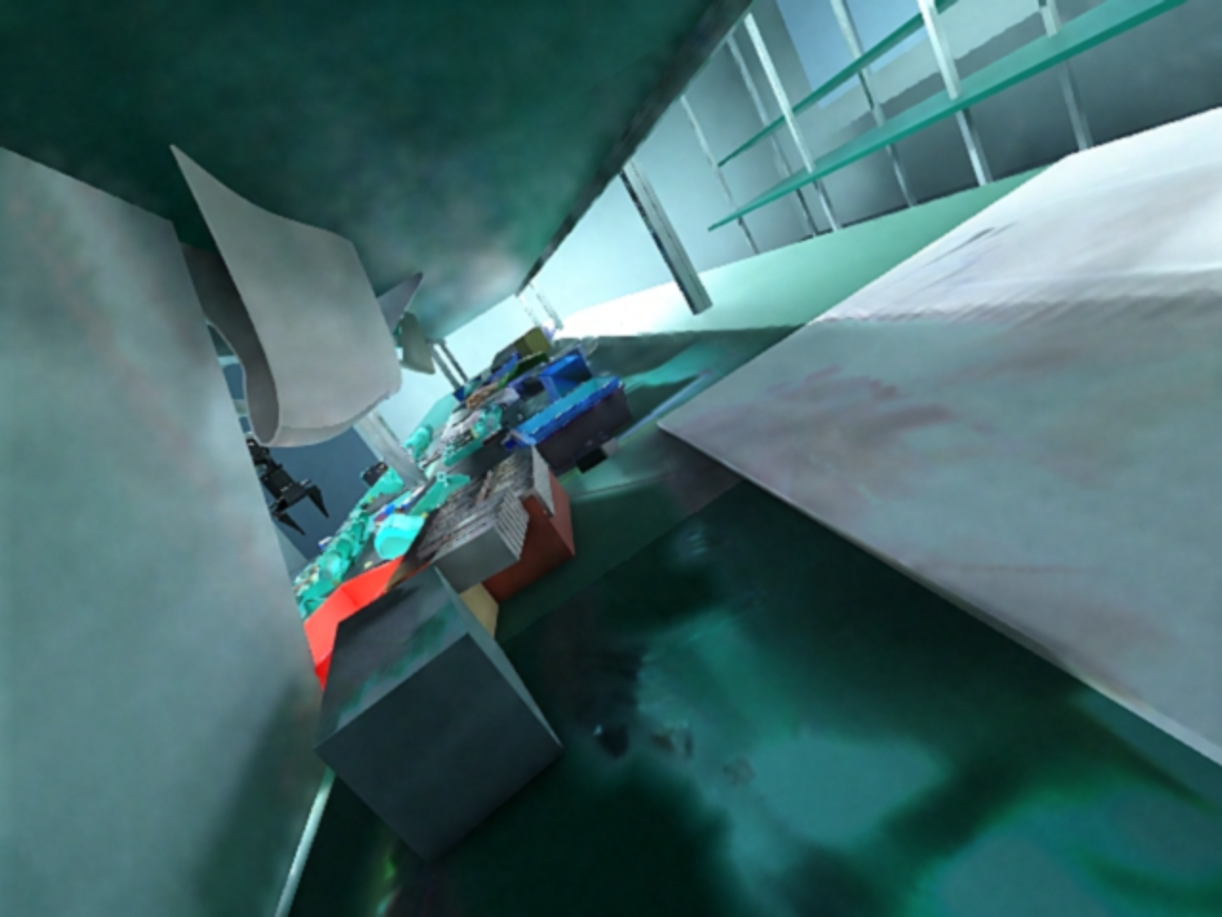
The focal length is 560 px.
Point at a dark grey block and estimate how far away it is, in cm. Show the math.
Pixel: (472, 742)
Edge pixels: (341, 779), (500, 647)
Span in pixels = sqrt((500 - 341)^2 + (779 - 647)^2) = 207 px
Physical span: about 11.8 cm
Depth = focal length * physical span / span in pixels = 560 * 11.8 / 207 = 31.9 cm
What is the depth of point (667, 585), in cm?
39.8
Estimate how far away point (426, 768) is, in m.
0.29
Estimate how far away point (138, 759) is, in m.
0.26
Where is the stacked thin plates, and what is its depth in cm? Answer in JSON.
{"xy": [474, 532], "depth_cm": 44.3}
